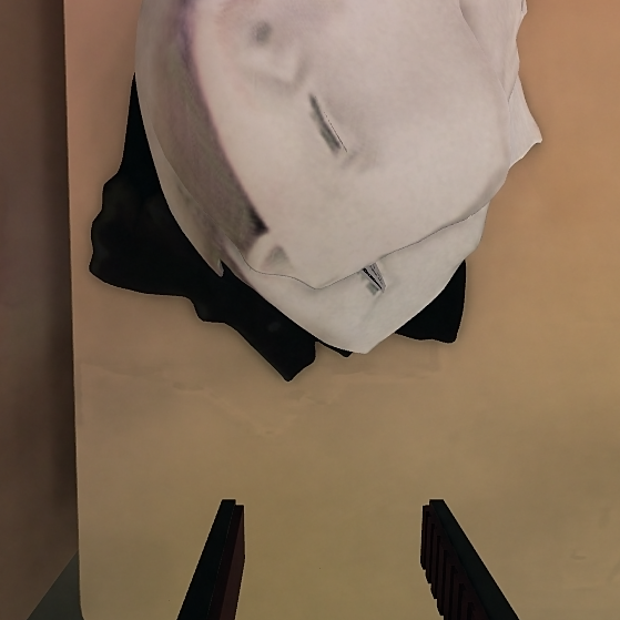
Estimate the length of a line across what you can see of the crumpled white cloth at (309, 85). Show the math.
Actual size ~ 16.8 cm
Edges: (154, 131), (474, 37)
Apparent size = sqrt((474 - 154)**2 + (131 - 37)**2) = 334 px
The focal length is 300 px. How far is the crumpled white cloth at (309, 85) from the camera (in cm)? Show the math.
Depth = focal length * actual size / apparent size = 300 * 16.8 / 334 = 15.1 cm
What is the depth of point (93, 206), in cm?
25.8
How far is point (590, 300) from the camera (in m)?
0.262
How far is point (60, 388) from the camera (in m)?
0.417
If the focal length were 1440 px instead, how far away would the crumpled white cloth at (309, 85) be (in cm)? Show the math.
Depth = focal length * actual size / apparent size = 1440 * 16.8 / 334 = 72.4 cm
